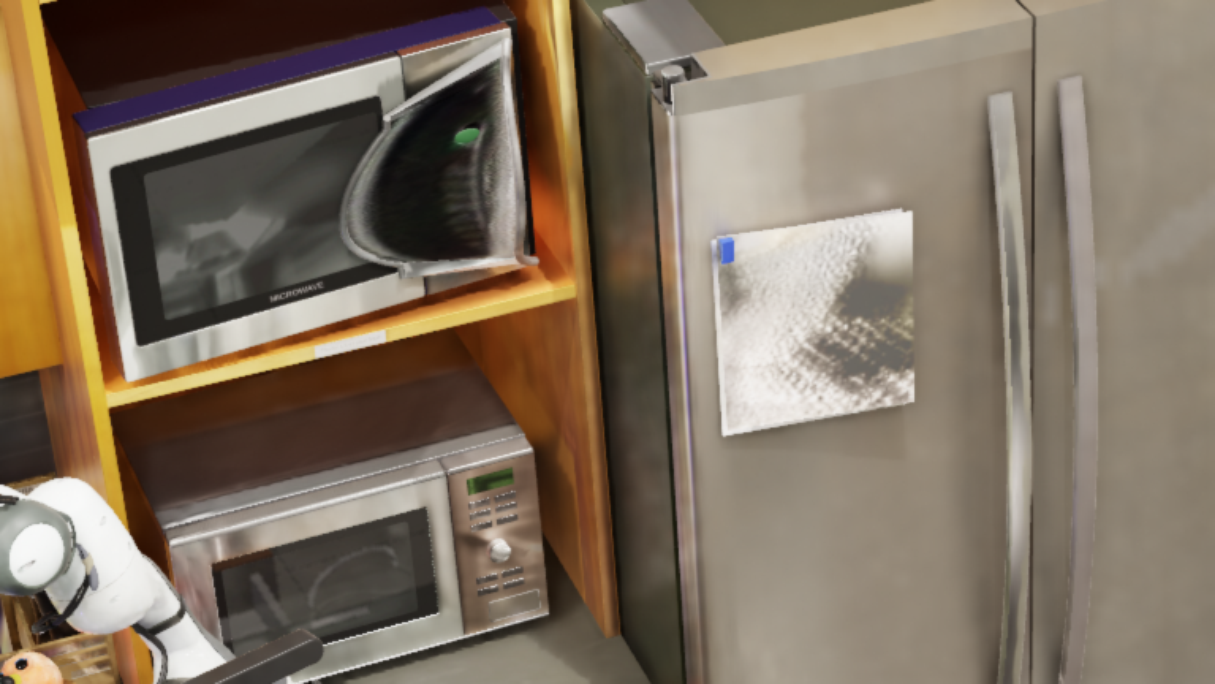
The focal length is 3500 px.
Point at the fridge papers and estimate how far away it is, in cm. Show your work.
Pixel: (834, 293)
Endpoints: (716, 327), (912, 316)
Apparent size = sqrt((912 - 716)**2 + (327 - 316)**2) = 196 px
Real size ~ 22.2 cm
Distance = focal length * real size / apparent size = 3500 * 22.2 / 196 = 396.4 cm
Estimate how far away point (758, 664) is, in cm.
414.0
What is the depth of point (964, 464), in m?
4.078
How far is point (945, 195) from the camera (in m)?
3.879
